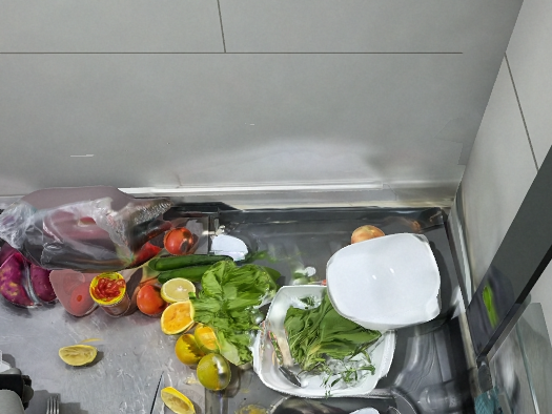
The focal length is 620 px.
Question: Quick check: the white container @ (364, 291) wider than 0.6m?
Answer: no

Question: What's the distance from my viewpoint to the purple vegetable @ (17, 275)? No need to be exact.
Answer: 1.4m

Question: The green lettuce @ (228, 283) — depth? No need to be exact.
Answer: 1.3m

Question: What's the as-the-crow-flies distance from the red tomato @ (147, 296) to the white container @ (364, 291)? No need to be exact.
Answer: 0.5m

